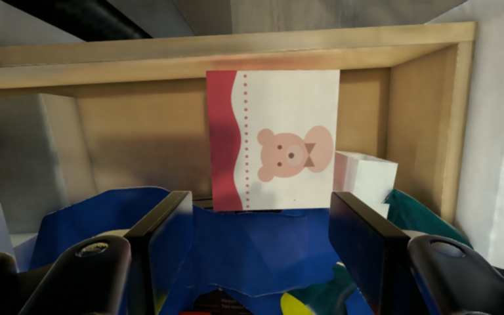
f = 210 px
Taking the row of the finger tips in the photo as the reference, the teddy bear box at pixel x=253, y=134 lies above it.
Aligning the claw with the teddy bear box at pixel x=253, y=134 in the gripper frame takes 2 millimeters to the left and 25 millimeters up.
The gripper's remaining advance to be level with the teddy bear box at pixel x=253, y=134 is 109 millimeters.
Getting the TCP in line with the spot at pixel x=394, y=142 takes 166 millimeters to the right and 13 millimeters up.
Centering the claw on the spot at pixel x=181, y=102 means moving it 87 millimeters to the left and 59 millimeters up.
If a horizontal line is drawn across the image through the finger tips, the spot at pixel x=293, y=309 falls below it.
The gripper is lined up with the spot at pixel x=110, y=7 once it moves 174 millimeters to the left and 172 millimeters up.
